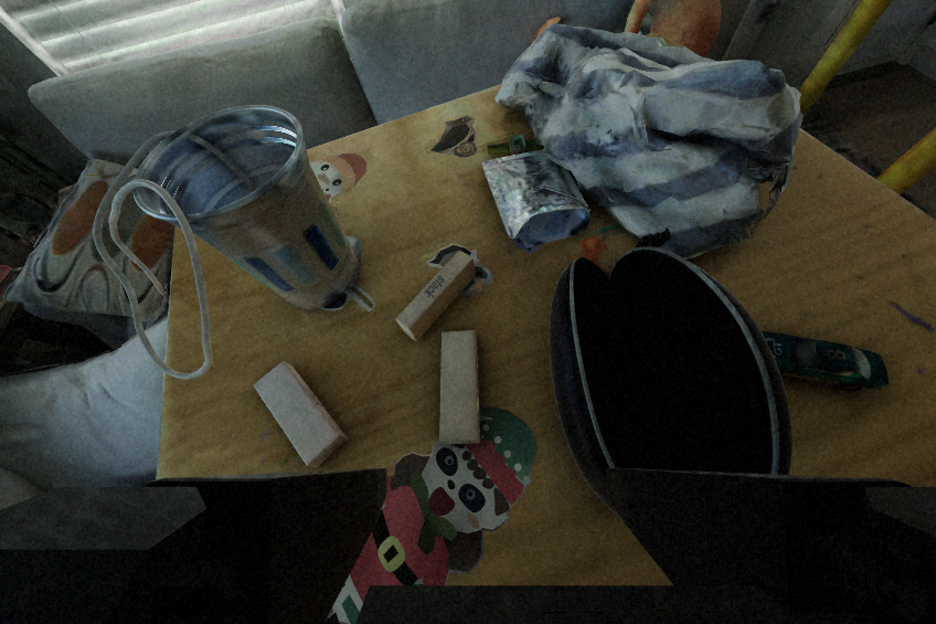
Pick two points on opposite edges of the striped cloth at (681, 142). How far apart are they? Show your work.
Actual size ≈ 26.9 cm
Opposite edges: (509, 70), (785, 186)
Size in the image = √((785 − 509)² + (186 − 70)²) = 299 px
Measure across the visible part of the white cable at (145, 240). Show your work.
Actual size ≈ 13.7 cm
Opposite edges: (129, 161), (173, 376)
Size in the image = √((173 − 129)² + (376 − 161)²) = 219 px
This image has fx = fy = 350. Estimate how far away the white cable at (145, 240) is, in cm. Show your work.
Depth = focal length × actual size ÷ size in the image = 350 × 13.7 ÷ 219 = 21.9 cm
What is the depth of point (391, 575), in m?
0.20
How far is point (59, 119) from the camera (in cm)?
94.2
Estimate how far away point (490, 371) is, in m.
0.25
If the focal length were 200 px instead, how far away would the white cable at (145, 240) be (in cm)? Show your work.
Depth = focal length × actual size ÷ size in the image = 200 × 13.7 ÷ 219 = 12.5 cm
